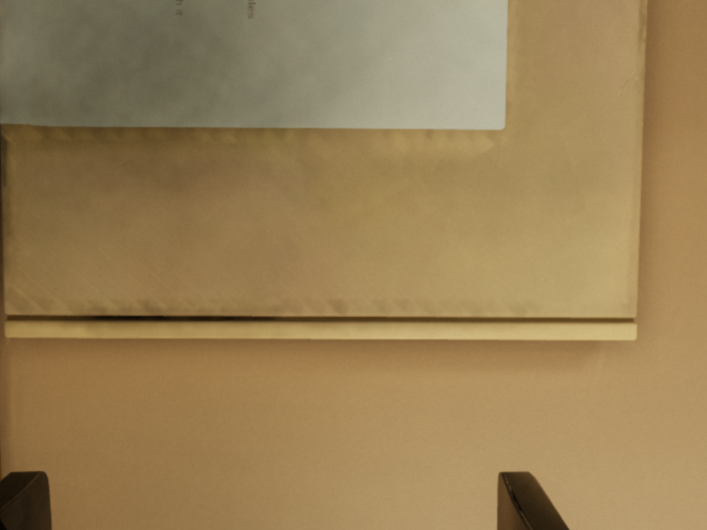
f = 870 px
Prompt: Along the viewing direction, how far away is pixel (608, 464)? Reply in plain English.
Response: Pixel (608, 464) sits about 250 millimeters away.

Prompt: Say whether pixel (493, 17) is located less than 340 millimeters from the camera that shot this. True or false?
Response: True

Prompt: Which is nearer to us in this shot, pixel (703, 473) or pixel (460, 38)? Reply in plain English.
Response: Pixel (460, 38) is nearer.

Prompt: Depth of pixel (194, 235) from the viewer? Reply in plain English.
Response: 219 millimeters.

